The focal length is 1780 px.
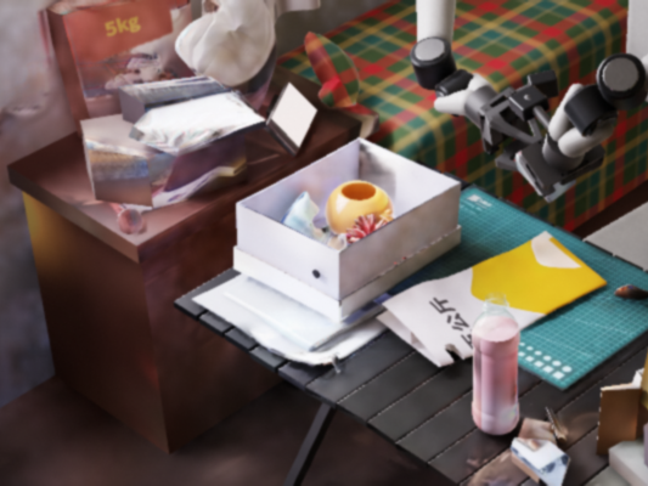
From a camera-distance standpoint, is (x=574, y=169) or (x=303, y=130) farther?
(x=303, y=130)

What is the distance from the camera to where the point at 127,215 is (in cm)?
282.0

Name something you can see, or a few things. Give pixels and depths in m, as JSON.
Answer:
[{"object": "small white packet", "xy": [548, 464], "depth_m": 2.293}, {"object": "plaid cushion", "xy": [347, 82], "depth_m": 3.115}]

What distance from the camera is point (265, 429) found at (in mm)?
3119

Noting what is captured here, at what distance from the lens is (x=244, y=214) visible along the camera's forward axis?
102.91 inches

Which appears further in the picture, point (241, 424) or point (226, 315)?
point (241, 424)

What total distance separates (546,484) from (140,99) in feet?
3.224

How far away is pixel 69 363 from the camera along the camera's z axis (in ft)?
10.519

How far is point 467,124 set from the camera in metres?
3.170

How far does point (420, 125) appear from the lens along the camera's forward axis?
3.110 metres

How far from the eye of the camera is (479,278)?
261.9cm

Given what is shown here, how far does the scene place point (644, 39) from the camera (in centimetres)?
276.5

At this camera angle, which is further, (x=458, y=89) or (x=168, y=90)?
(x=168, y=90)

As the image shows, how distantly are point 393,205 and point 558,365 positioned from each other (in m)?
0.401

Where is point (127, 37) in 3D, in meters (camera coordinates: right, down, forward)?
(-0.328, -0.343, 2.976)

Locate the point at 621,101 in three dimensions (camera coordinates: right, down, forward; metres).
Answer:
(0.387, -0.184, 2.313)

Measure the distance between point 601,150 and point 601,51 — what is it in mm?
982

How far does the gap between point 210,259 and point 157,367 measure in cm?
20.1
